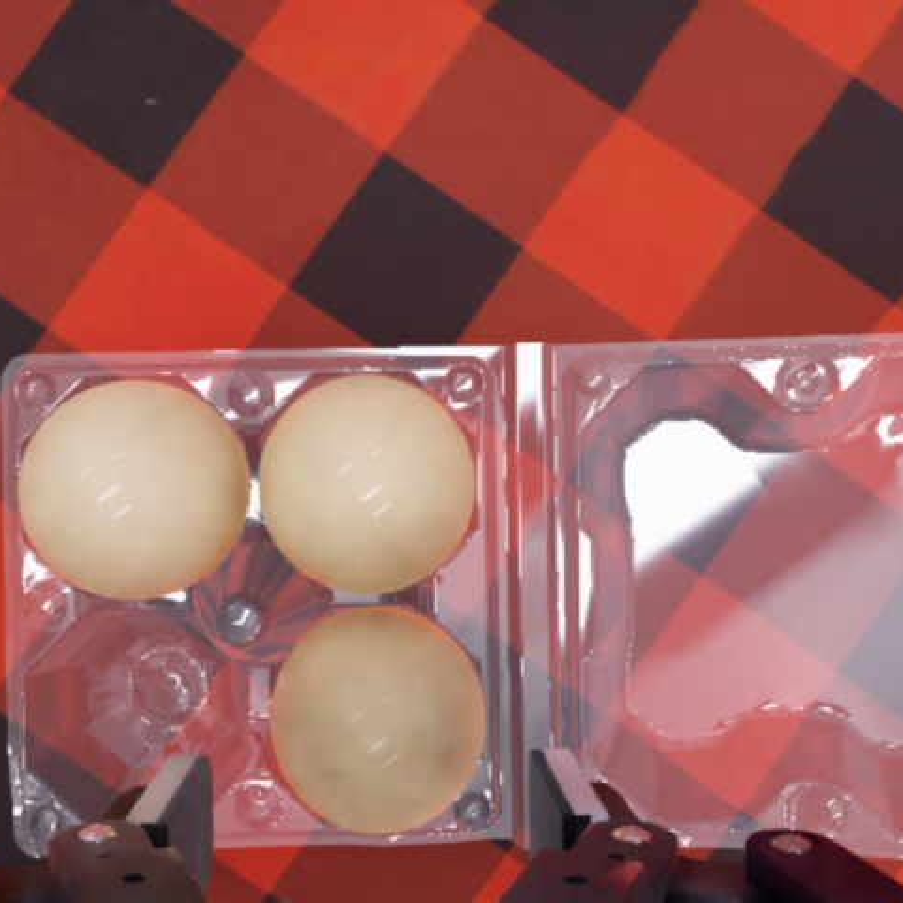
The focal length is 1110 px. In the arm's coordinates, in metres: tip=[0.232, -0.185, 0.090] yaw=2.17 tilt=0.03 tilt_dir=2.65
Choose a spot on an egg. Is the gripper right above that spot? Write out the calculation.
Egg: at (380, 702)
Spot straight below the gripper: (371, 786)
Error right in the picture ≈ 0.002 m
Error up in the picture ≈ 0.015 m
Picture right, in the arm's axes = (cos(yaw), sin(yaw)) = (cos(2.17), sin(2.17)) = (-0.564, 0.826)
Picture up, in the arm's axes = (-sin(yaw), cos(yaw)) = (-0.826, -0.564)
Move = error right * picture right + error up * picture up = 0.002 * (-0.564, 0.826) + 0.015 * (-0.826, -0.564) = (-0.014, -0.007) m
Target = tip + move = (0.232, -0.185) + (-0.014, -0.007) = (0.218, -0.192) m
Distance to move = sqrt((-0.014)^2 + (-0.007)^2) = 0.016 m
Lined up (within 0.02 m)? 0.016 < 0.02, so yes
